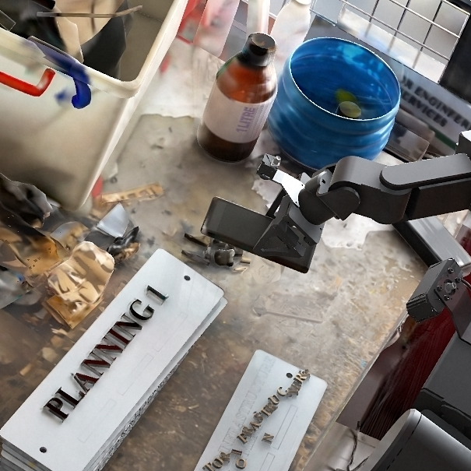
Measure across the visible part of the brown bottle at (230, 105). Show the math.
True span ≈ 9.7 cm
Opposite edges: (208, 97), (266, 120)
Span in pixels = √((266 − 208)² + (120 − 97)²) = 62 px
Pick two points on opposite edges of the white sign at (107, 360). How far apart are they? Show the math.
True span ≈ 11.8 cm
Opposite edges: (80, 338), (146, 391)
Span in pixels = √((146 − 80)² + (391 − 338)²) = 85 px
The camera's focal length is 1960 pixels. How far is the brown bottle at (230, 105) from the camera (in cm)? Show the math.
Depth = focal length × true span ÷ span in pixels = 1960 × 9.7 ÷ 62 = 306.6 cm
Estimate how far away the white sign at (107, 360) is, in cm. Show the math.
Depth = focal length × true span ÷ span in pixels = 1960 × 11.8 ÷ 85 = 272.1 cm
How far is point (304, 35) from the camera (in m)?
3.28
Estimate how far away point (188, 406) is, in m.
2.79
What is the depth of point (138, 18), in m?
3.28
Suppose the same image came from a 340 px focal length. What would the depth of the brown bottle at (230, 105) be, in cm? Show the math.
Depth = focal length × true span ÷ span in pixels = 340 × 9.7 ÷ 62 = 53.2 cm
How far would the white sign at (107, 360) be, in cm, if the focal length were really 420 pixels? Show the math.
Depth = focal length × true span ÷ span in pixels = 420 × 11.8 ÷ 85 = 58.3 cm
